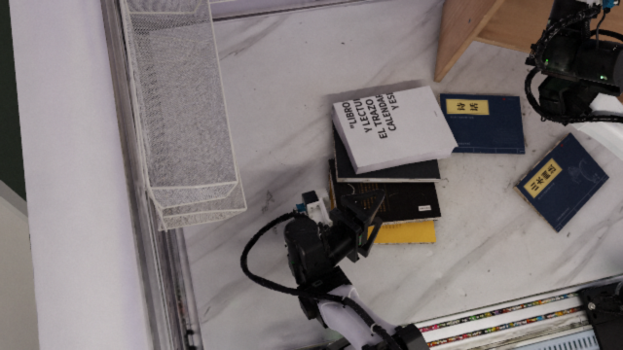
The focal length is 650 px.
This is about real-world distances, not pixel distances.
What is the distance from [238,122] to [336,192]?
24.9 centimetres

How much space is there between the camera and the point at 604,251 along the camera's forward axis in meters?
1.360

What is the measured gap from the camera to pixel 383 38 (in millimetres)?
1428

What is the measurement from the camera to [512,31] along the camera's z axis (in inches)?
48.43

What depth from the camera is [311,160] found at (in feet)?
4.346

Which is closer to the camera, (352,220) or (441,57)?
(352,220)

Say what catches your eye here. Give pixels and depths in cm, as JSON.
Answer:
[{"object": "dark book", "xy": [416, 170], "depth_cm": 130.2}, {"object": "white mesh basket", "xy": [151, 192], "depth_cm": 86.6}, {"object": "yellow book", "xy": [413, 232], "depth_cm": 129.6}, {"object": "blue book", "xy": [556, 180], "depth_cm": 137.5}, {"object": "white book", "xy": [374, 141], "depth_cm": 128.1}]

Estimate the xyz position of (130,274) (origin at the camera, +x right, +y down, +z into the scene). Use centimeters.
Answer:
(-20.3, 11.2, 72.6)

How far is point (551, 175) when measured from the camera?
1.375 meters

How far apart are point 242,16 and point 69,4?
864mm

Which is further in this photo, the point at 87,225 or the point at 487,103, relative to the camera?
the point at 487,103

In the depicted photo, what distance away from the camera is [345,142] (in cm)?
130.5

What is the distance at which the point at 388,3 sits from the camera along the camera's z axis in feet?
4.776

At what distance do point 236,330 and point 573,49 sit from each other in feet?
2.473

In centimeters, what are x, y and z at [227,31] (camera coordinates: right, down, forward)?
(-17.9, -30.6, 138.0)

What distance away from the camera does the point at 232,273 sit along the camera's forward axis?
123.8 cm

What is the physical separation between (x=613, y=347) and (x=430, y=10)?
81.1cm

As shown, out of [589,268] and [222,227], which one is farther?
[589,268]
